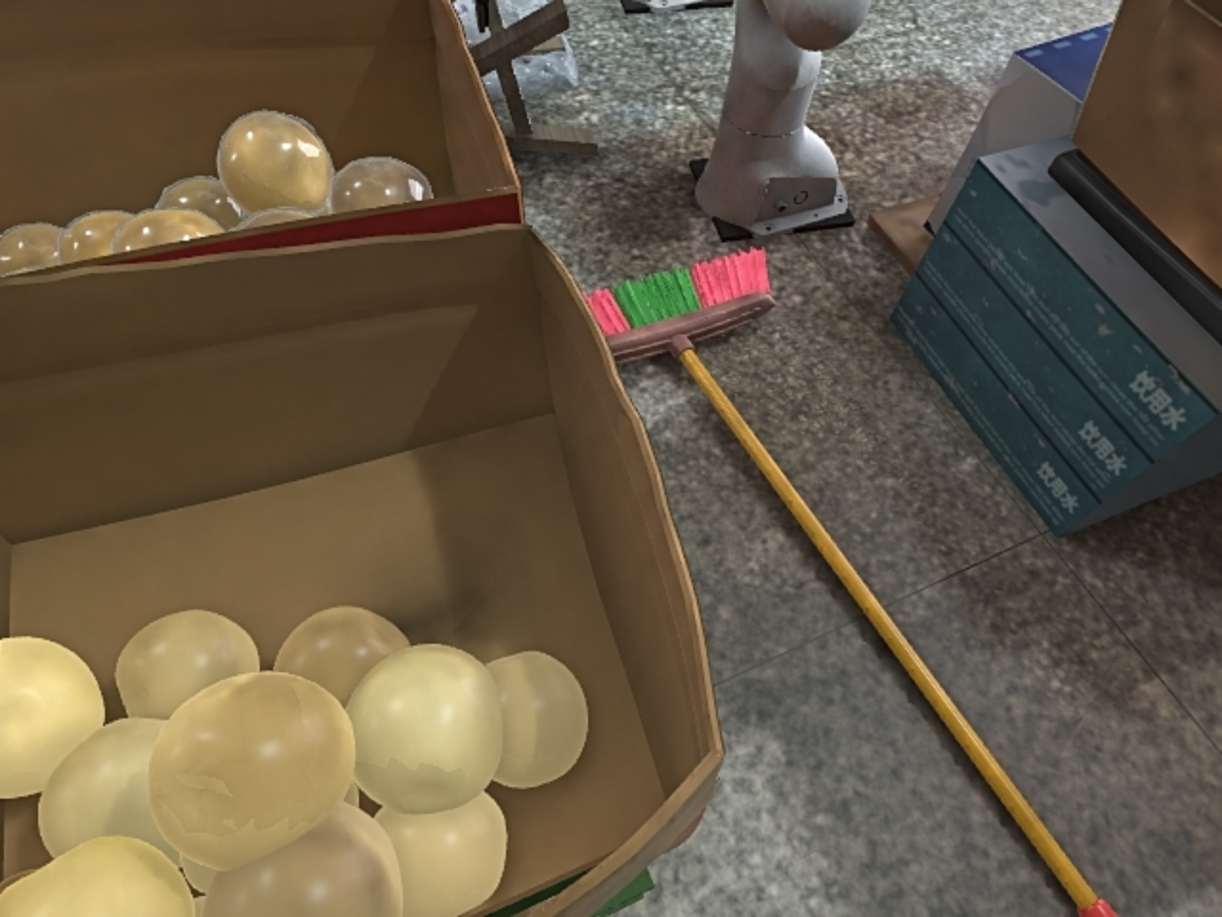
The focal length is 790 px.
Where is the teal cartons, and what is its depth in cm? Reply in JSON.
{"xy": [1064, 419], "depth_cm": 83.2}
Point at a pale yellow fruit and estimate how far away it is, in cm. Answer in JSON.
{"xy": [281, 755], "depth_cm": 33.4}
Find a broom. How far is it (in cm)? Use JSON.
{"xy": [663, 308], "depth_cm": 98.6}
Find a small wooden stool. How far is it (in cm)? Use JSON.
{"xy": [501, 50], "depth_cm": 105.0}
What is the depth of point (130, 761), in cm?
40.0
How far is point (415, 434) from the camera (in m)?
0.59
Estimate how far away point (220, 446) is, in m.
0.53
